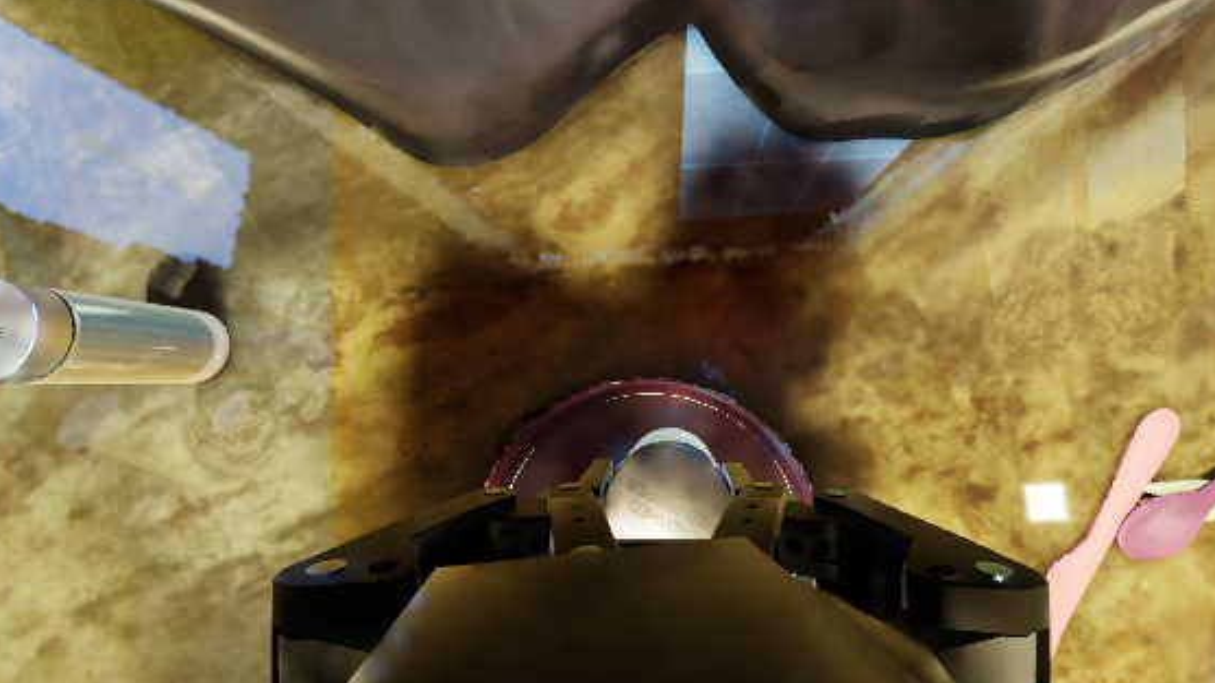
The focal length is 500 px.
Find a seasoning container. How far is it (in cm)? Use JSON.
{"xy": [134, 328], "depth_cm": 24.4}
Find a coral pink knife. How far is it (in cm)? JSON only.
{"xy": [1131, 481], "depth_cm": 28.8}
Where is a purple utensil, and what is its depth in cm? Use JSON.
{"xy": [1159, 518], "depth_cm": 28.3}
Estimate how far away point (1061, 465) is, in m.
0.294
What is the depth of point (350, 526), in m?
0.289
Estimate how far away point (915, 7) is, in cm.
25.9
